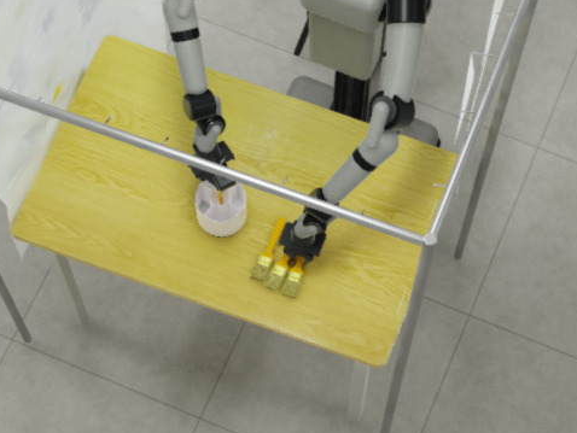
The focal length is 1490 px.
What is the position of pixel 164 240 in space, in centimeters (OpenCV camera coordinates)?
(-30.5, 6.0, 367.7)

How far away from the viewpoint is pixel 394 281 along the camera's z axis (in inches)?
143.10

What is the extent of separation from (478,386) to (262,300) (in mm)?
963

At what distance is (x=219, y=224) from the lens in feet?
11.83

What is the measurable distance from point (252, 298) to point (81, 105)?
0.69 meters

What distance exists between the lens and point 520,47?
328.3 cm

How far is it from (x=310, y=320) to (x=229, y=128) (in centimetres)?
55.5

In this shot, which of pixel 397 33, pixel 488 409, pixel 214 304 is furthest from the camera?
pixel 488 409

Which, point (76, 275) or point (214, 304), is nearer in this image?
point (214, 304)

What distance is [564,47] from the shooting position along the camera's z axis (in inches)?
186.70

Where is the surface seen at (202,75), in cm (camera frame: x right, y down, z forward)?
(-19.1, -31.3, 332.0)

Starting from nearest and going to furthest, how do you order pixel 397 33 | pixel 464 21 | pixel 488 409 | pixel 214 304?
1. pixel 397 33
2. pixel 214 304
3. pixel 488 409
4. pixel 464 21

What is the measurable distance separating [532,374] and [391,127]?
132.3 cm

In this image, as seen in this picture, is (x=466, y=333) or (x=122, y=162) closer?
(x=122, y=162)

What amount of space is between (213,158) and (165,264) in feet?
1.19

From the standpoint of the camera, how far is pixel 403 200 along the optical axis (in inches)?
146.47

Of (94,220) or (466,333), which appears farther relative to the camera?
(466,333)

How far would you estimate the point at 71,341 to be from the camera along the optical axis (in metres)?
4.35

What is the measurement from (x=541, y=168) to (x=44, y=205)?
1636 mm

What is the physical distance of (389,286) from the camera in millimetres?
3630

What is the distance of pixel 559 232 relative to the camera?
4.49 metres

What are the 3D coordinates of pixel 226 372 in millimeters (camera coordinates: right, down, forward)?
(-180, 452, 4314)

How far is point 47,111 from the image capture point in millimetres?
2753
